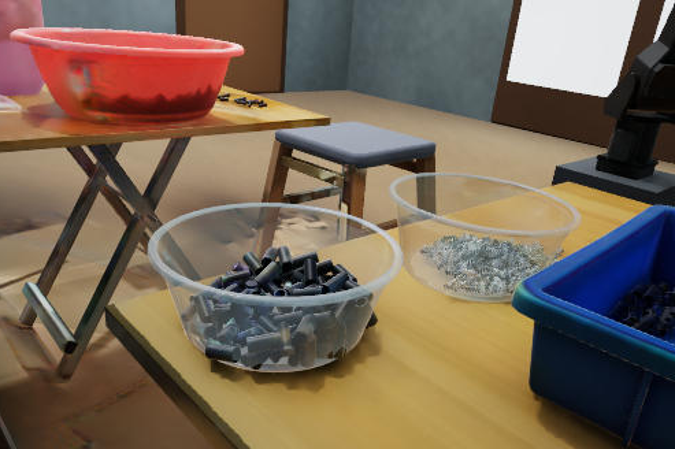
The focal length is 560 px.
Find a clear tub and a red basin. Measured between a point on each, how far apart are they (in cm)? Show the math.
Clear tub: pixel (340, 316), depth ≈ 28.5 cm
Red basin: pixel (126, 84), depth ≈ 77.6 cm
Gap in the image plane ≈ 39.1 cm
Depth gap = 77.6 − 28.5 = 49.1 cm
Total distance = √(gap in the image plane² + depth gap²) = √(39.1² + 49.1²) = 62.8 cm
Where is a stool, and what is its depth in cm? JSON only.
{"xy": [375, 143], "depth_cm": 141.7}
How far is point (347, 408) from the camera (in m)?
0.278
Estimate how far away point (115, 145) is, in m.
1.190
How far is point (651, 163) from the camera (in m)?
0.787
